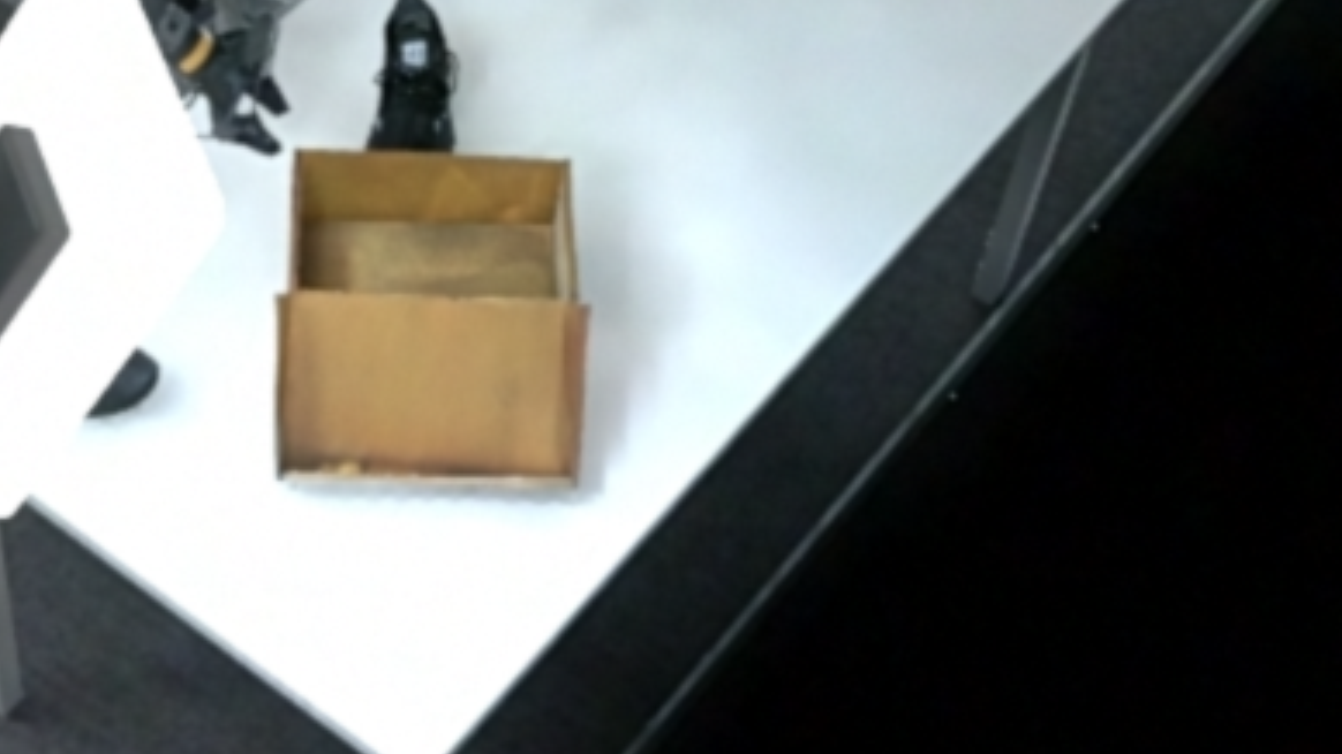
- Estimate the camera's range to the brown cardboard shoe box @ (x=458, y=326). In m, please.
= 2.86
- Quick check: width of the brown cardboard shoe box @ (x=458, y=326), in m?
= 0.34
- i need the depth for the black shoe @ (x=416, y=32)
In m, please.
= 3.24
